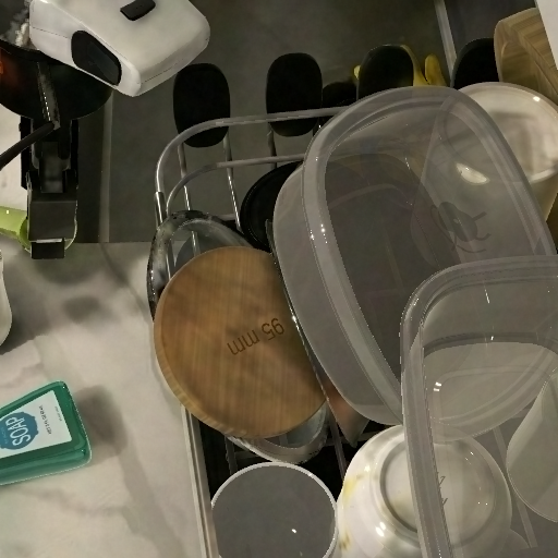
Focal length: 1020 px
Operator: Of the point at x=555, y=56 and the green bottle at x=29, y=435, which lies nearer to the camera? Use a full sentence.
Robot: Of the green bottle at x=29, y=435 and the point at x=555, y=56, the one nearer the lens is the point at x=555, y=56.
Operator: Distance, the point at x=108, y=323 to the dish rack at x=205, y=117? In centimetres, please. Use a full sentence.
Robot: The direct distance between the point at x=108, y=323 and the dish rack at x=205, y=117 works out to 15.2 cm.
Operator: what is distance of the dish rack at x=205, y=117 to the camera
In centimetres, please. Use a full sentence.
Robot: The image puts the dish rack at x=205, y=117 at a depth of 64.2 cm.
Operator: From where this photo was taken, how far away is the point at x=401, y=76? In centimetres, please. Use a full sentence.
Robot: Measured from the camera, the point at x=401, y=76 is 64.9 cm away.
Operator: Let me know the depth of the point at x=108, y=323. In centimetres, please. Use a full sentence.
Robot: Measured from the camera, the point at x=108, y=323 is 68.0 cm away.
